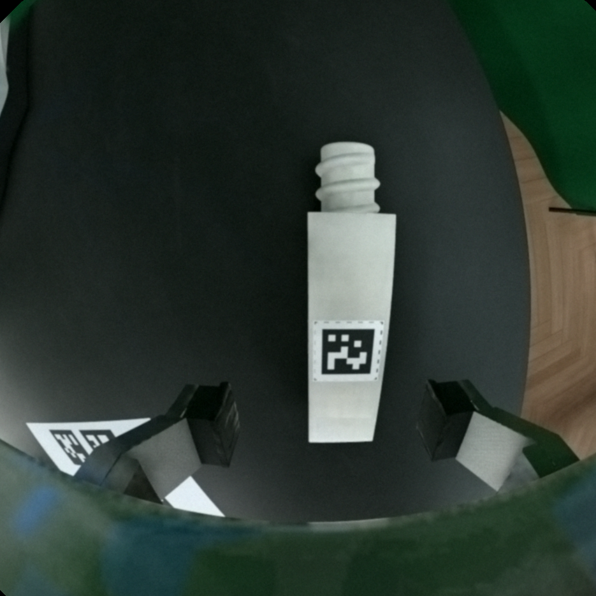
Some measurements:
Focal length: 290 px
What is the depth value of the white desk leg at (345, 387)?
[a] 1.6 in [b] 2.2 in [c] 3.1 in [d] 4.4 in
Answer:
[d] 4.4 in
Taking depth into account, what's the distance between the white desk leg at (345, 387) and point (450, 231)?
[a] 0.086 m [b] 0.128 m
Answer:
[a] 0.086 m
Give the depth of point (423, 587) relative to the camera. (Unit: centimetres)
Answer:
1.7 cm
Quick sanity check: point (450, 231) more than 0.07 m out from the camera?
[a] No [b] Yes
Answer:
[b] Yes
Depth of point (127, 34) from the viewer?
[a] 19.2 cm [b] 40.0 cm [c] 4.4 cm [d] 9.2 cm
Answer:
[d] 9.2 cm
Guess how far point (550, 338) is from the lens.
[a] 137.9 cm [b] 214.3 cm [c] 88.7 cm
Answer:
[c] 88.7 cm
